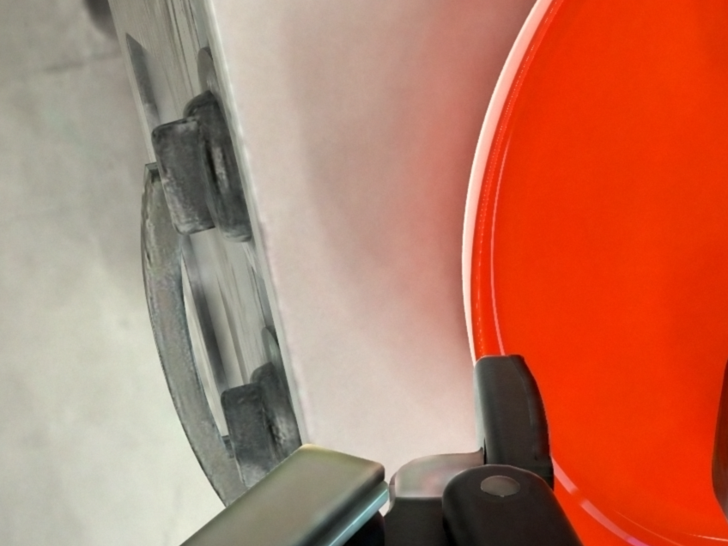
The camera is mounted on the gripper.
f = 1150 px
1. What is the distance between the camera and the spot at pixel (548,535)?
112 mm
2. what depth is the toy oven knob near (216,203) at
278 mm
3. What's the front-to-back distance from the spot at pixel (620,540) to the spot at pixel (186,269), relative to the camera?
317 mm
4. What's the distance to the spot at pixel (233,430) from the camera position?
312 mm
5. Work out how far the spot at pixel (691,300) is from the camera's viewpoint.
243 mm
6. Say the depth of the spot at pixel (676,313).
243 mm
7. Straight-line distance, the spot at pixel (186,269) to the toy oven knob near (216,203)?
295 mm
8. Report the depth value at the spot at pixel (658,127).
229 mm
